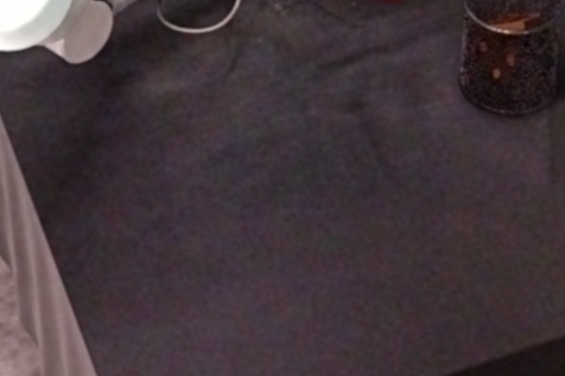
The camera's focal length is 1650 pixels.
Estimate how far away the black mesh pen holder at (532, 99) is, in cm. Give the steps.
Actual size ≈ 7.9 cm
Edges: (463, 40), (557, 44)
Size in the image = √((557 - 463)² + (44 - 40)²) = 94 px
Depth = focal length · actual size / size in the image = 1650 · 7.9 / 94 = 138.7 cm
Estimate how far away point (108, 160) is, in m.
1.44
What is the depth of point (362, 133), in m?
1.44
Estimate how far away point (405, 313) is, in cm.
128.6
